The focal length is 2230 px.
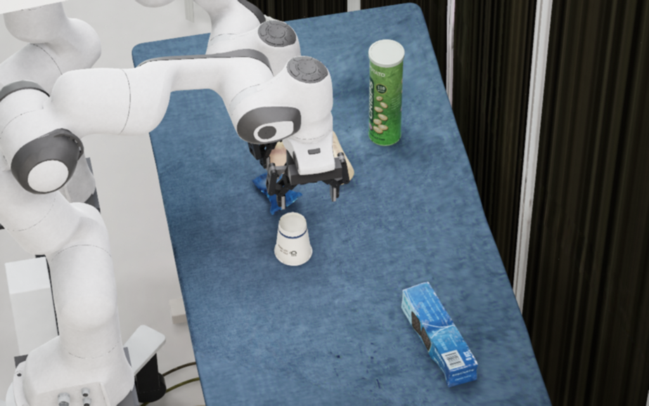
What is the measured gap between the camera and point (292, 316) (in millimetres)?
4263

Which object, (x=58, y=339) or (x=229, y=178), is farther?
(x=229, y=178)

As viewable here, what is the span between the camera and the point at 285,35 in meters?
4.108

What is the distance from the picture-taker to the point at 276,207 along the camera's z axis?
442.4cm

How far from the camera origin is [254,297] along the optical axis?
4295 millimetres

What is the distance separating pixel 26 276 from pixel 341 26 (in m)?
0.944

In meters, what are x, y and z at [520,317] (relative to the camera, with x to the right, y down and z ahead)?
(0.373, 0.218, 4.259)

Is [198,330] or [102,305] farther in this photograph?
[198,330]

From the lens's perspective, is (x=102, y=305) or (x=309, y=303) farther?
(x=309, y=303)

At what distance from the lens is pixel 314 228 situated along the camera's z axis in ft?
14.477

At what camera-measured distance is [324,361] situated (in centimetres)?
419.1

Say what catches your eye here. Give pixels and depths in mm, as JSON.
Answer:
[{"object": "blue cookie box", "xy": [421, 309], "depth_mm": 4208}, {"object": "green can", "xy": [387, 108], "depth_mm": 4479}, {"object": "white paper cup", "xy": [288, 235], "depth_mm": 4297}]

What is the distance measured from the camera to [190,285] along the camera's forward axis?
14.159 ft

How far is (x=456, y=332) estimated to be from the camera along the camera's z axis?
417.1 centimetres

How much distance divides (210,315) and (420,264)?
423 millimetres

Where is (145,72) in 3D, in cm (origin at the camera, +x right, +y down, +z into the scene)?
(-29.6, -21.6, 369.3)

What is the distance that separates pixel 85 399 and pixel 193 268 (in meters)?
0.395

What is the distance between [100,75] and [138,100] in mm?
74
